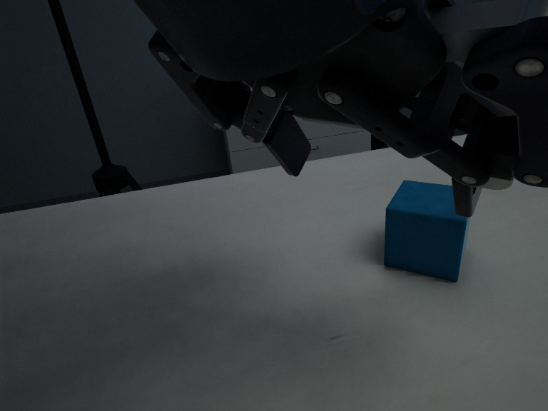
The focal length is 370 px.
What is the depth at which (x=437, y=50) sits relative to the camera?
9.4 centimetres

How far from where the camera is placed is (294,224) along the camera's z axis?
0.344m

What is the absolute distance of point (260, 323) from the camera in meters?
0.238

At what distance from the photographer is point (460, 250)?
239 millimetres

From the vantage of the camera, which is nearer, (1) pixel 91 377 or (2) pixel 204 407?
(2) pixel 204 407

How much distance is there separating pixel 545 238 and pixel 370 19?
0.285 metres

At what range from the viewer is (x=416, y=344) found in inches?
8.31

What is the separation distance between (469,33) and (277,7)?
0.161 feet

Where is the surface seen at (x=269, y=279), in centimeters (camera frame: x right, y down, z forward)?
(-0.3, 5.5, 27.6)

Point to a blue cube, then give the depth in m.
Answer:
(415, 240), 0.252 m

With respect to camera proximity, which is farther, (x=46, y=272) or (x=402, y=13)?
(x=46, y=272)

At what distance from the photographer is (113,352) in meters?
0.228

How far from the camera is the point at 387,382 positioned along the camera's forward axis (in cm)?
19.2

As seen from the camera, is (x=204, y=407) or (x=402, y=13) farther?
(x=204, y=407)

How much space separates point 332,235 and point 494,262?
0.122 m

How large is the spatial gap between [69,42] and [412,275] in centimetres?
80.1

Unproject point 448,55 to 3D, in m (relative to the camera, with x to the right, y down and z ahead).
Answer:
(0.046, -0.039, 0.098)

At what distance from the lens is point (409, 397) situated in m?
0.184
